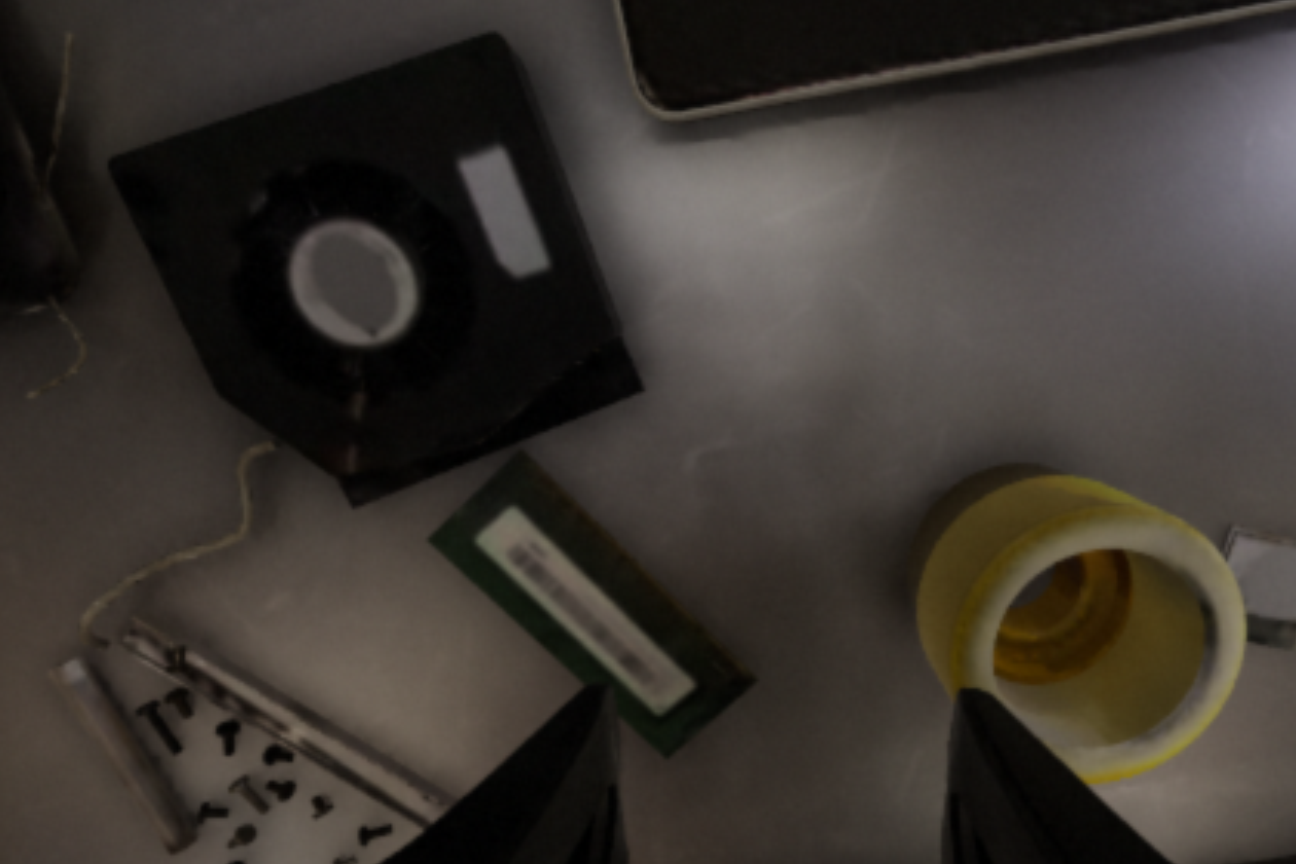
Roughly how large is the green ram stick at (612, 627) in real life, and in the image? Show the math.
Real size ≈ 6.8 cm
Edge pixels: (474, 493), (709, 722)
Apparent size = √((709 - 474)² + (722 - 493)²) = 328 px
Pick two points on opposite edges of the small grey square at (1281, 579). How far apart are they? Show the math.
Real size ≈ 2.4 cm
Edge pixels: (1267, 644), (1291, 537)
Apparent size = √((1291 - 1267)² + (644 - 537)²) = 110 px
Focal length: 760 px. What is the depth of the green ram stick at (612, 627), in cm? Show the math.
Depth = focal length · real size / apparent size = 760 · 6.8 / 328 = 15.8 cm
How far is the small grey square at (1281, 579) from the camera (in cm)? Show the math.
Depth = focal length · real size / apparent size = 760 · 2.4 / 110 = 16.6 cm
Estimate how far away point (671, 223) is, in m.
0.143
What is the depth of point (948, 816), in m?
0.089
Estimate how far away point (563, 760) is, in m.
0.076
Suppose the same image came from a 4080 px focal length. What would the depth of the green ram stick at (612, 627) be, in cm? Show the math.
Depth = focal length · real size / apparent size = 4080 · 6.8 / 328 = 84.6 cm
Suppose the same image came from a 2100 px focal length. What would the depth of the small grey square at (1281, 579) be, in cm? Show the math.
Depth = focal length · real size / apparent size = 2100 · 2.4 / 110 = 45.8 cm
